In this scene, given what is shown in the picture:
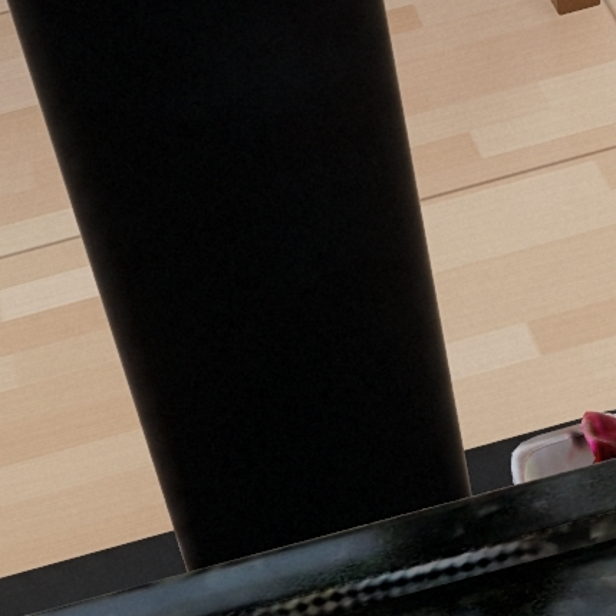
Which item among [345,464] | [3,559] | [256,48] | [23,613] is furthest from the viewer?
[3,559]

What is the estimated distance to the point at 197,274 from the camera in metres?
0.96

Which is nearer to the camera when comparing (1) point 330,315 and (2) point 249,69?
(2) point 249,69

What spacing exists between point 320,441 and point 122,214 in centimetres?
17.4

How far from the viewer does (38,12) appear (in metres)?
0.86

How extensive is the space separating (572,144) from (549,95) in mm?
90

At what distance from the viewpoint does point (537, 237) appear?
7.067 feet

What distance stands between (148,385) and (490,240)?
119.6 centimetres

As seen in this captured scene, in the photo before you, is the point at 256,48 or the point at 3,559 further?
the point at 3,559

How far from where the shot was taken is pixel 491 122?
230.3 cm

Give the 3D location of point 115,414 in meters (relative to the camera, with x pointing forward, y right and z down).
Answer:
(2.071, -0.183, 0.101)

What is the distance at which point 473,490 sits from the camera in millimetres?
1482

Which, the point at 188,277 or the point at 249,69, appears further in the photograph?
the point at 188,277

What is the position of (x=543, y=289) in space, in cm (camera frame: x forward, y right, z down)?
(209.6, 22.7, -1.8)

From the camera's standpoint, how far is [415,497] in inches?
42.57

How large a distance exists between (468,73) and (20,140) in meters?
0.50

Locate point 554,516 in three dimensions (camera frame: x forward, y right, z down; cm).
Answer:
(62.0, 7.1, 5.9)

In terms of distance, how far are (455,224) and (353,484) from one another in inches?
45.03

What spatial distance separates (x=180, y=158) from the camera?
3.019 feet

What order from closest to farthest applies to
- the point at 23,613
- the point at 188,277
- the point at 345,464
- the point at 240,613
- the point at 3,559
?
1. the point at 240,613
2. the point at 188,277
3. the point at 345,464
4. the point at 23,613
5. the point at 3,559

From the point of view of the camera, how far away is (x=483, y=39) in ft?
7.93

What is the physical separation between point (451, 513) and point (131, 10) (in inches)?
12.60

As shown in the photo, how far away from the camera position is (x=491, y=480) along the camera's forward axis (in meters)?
1.49
